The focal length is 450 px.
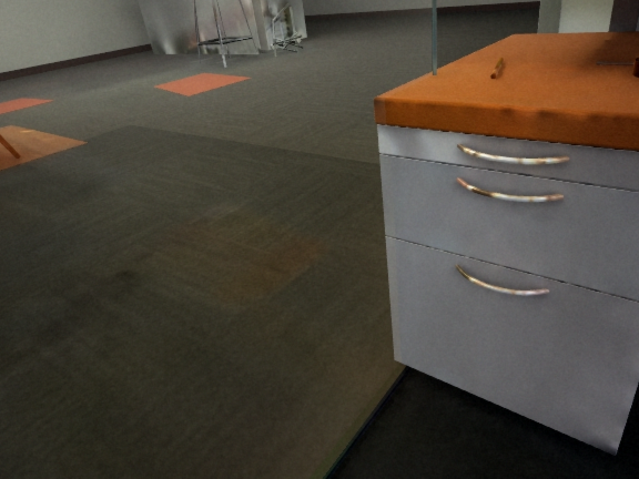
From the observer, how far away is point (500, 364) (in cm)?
72.1

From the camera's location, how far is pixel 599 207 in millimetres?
510

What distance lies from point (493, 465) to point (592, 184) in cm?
48.1

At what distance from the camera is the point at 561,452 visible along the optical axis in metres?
0.713

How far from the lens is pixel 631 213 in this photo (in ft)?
1.608

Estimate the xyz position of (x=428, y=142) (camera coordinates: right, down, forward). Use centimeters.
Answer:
(15.5, -13.5, 61.9)

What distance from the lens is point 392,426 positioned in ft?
2.655

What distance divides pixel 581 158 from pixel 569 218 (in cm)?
8.0

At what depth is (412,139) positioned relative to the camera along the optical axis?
0.634 meters

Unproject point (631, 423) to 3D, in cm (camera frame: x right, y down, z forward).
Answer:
(53.9, 31.5, 73.7)

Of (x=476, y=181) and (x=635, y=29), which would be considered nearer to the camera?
(x=476, y=181)

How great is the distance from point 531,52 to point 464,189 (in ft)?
1.182

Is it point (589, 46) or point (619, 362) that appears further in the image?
point (589, 46)

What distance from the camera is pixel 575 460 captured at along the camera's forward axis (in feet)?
2.292

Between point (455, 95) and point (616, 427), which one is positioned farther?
point (616, 427)

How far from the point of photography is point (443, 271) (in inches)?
27.91

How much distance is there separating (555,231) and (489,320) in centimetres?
19.8
